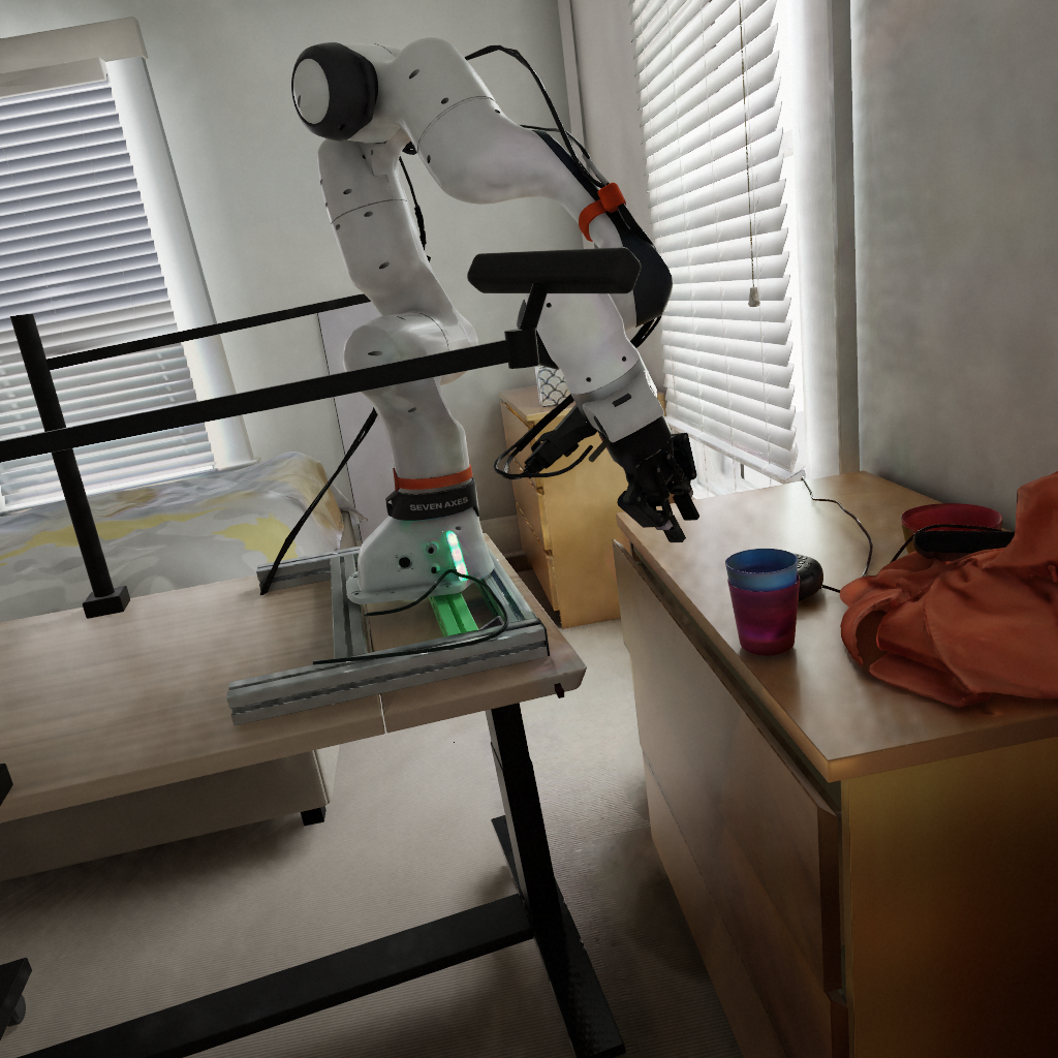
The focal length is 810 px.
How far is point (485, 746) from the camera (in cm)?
222.6
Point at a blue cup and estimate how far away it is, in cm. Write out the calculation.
Position in the image: (764, 578)
Endpoints: (726, 570), (797, 570)
Size in pixels = 797 − 726 = 71 px
Physical size ≈ 7.3 cm
Distance from the camera = focal length × physical size ÷ size in pixels = 810 × 7.3 ÷ 71 = 83.3 cm
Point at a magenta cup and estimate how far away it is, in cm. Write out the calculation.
Position in the image: (767, 627)
Endpoints: (734, 618), (796, 613)
Size in pixels = √((796 − 734)² + (618 − 613)²) = 62 px
Physical size ≈ 6.5 cm
Distance from the camera = focal length × physical size ÷ size in pixels = 810 × 6.5 ÷ 62 = 84.9 cm
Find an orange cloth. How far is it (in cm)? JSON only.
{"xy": [982, 625], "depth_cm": 76.4}
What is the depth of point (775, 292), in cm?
161.3
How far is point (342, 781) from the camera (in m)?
2.156
